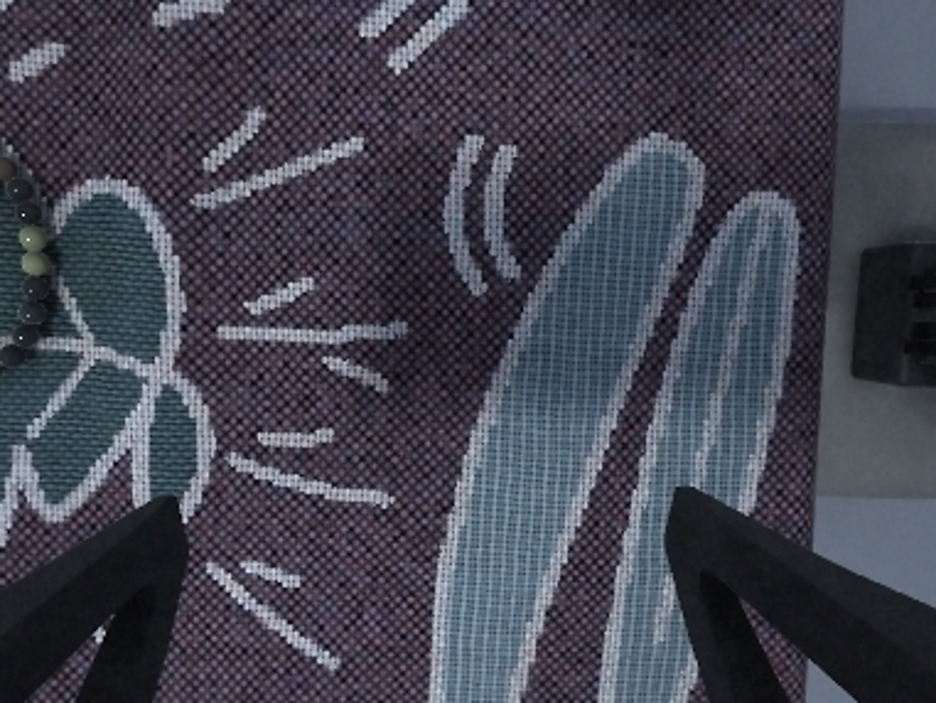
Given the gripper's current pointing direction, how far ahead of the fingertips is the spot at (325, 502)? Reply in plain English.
Measured along the approach axis, the fingertips are short of the spot at (325, 502) by 7.9 cm.
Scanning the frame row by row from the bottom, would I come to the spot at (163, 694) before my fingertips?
Yes.
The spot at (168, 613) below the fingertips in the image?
Yes.
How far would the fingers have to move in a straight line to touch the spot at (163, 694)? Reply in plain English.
Distance from the claw tips to the spot at (163, 694) is estimated at 16.4 cm.
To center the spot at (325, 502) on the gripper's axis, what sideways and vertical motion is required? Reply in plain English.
In gripper coordinates, pointing the fingers straight at the spot at (325, 502) calls for a shift of 3.4 cm left and 6.5 cm down.
